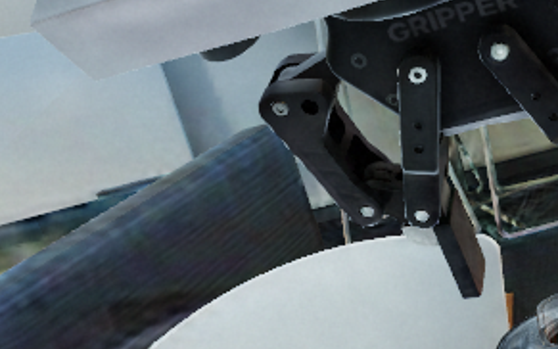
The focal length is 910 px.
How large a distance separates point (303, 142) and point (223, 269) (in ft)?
5.92

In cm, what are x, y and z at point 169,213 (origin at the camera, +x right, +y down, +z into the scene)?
(-23.1, 8.5, 195.6)

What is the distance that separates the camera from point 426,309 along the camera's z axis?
110.8 centimetres

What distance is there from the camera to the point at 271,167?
2.31 meters

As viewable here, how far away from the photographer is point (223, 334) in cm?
111.1

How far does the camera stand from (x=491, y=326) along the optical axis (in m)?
1.08

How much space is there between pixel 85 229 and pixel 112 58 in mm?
1706

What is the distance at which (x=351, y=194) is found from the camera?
31.0cm

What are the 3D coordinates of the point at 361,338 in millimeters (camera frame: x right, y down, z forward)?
(104, 206, 1130)

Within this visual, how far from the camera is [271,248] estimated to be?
2260mm

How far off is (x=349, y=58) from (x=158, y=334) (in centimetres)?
165.4

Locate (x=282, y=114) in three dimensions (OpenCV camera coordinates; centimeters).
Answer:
(0.1, -1.9, 29.6)

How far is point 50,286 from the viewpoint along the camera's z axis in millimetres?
1655

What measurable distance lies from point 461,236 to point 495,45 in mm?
85

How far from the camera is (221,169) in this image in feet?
7.00

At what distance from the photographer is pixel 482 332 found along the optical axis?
1.09m

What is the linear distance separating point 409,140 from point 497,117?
2.8 cm
